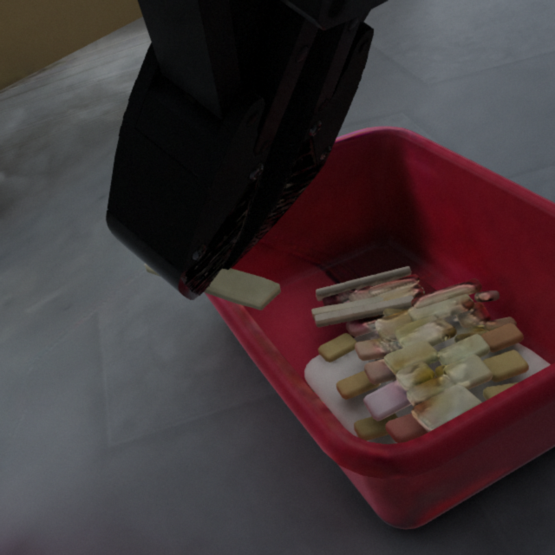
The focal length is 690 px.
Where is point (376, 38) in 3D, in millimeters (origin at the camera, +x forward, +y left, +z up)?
(659, -96, 230)

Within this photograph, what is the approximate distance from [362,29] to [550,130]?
0.332 m

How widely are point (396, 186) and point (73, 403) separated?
19.2 cm

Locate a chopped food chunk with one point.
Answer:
(478,373)

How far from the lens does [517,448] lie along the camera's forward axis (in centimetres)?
22.9

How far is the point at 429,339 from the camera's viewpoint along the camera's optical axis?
0.265 meters

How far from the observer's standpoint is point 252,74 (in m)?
0.147

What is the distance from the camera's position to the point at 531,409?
196mm

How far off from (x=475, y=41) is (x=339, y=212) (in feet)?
1.122

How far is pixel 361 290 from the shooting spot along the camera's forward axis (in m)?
0.317

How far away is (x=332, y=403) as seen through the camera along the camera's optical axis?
0.279 m

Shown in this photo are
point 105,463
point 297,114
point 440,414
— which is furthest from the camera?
point 105,463

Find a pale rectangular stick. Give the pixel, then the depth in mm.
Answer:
[316, 310], 310 mm

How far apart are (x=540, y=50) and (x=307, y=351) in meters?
0.399

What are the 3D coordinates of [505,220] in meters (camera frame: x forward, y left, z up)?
(0.290, -0.096, 0.024)

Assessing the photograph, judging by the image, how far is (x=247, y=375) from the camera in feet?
1.012

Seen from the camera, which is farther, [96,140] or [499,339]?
[96,140]

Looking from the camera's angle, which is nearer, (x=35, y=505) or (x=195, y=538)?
(x=195, y=538)

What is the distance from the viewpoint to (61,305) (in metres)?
0.375
